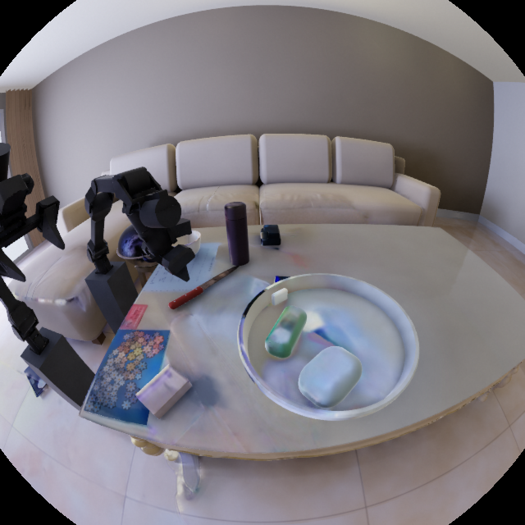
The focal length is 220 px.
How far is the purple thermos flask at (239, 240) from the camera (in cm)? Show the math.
True span ≈ 6.0 cm
Endpoints: (228, 242), (248, 240)
Span in the image = √((248 - 228)² + (242 - 240)²) = 20 px
Depth = focal length × true span / span in the image = 220 × 6.0 / 20 = 66.0 cm
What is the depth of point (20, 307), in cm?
31.9
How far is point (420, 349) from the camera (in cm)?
37.4
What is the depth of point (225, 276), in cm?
63.0
